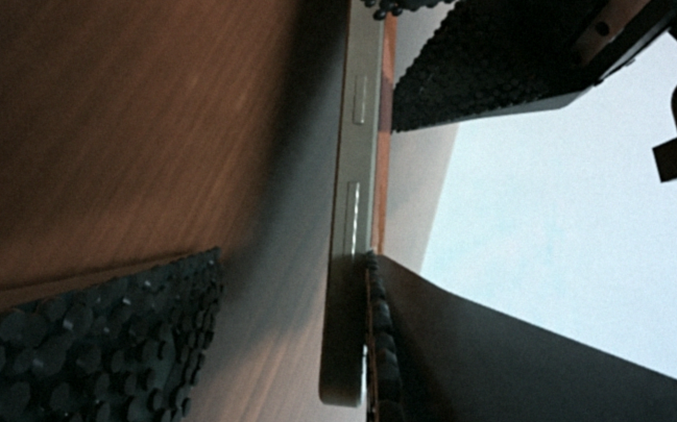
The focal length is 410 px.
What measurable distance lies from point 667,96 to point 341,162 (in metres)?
0.656

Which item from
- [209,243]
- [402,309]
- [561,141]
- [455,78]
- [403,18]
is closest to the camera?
[402,309]

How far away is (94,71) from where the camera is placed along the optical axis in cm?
6.8

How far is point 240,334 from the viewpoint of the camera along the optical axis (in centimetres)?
13.0

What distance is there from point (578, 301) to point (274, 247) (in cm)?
43.6

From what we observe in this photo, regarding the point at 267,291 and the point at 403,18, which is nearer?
the point at 267,291

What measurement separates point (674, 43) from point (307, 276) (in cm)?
70.1

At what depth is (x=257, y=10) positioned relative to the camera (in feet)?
0.338

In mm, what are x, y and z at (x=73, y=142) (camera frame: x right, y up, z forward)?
(-43, 11, 68)

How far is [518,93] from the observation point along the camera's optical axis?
156 millimetres

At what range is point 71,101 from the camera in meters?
0.066

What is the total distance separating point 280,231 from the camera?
14.0cm

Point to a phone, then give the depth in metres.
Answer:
(345, 351), 0.077 metres

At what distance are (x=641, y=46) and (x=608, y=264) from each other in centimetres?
39.8

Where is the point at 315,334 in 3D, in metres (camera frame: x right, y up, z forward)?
(-0.011, -0.058, 0.194)

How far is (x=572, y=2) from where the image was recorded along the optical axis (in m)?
0.133

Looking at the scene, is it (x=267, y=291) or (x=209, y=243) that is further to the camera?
(x=267, y=291)

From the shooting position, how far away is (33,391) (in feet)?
0.135
